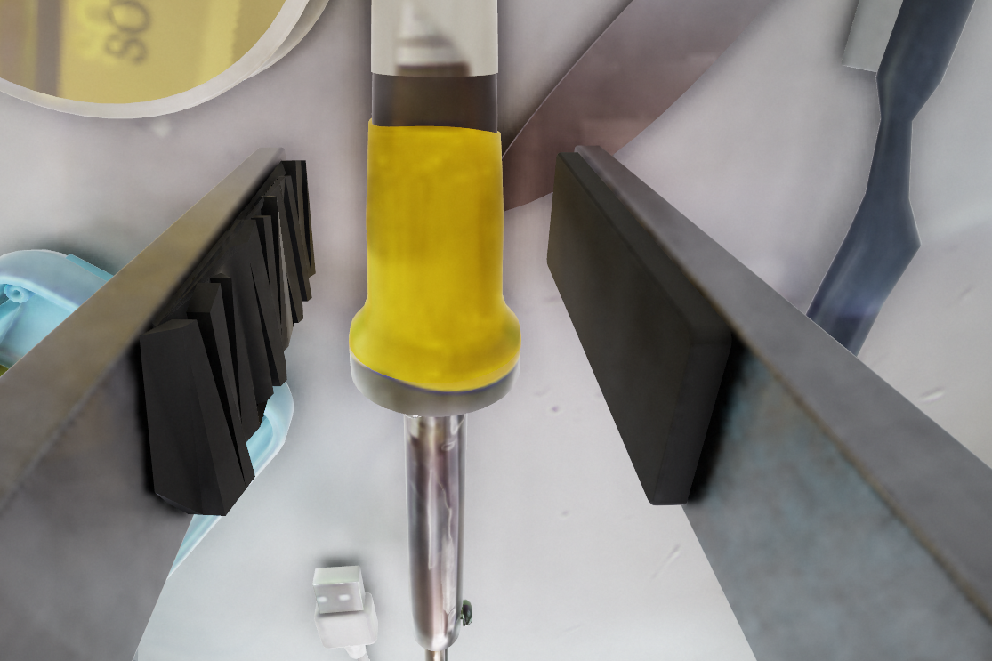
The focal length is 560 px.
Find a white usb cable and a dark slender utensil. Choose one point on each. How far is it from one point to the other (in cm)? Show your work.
White usb cable: at (341, 602), depth ~ 14.8 cm
Dark slender utensil: at (935, 5), depth ~ 8.2 cm
Gap in the image plane ~ 16.5 cm
Depth gap = 14.8 - 8.2 = 6.6 cm
Straight-line distance = sqrt(gap in the image plane**2 + depth gap**2) = sqrt(16.5**2 + 6.6**2) = 17.8 cm
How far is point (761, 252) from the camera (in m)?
0.115
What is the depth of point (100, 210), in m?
0.105
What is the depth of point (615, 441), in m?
0.137
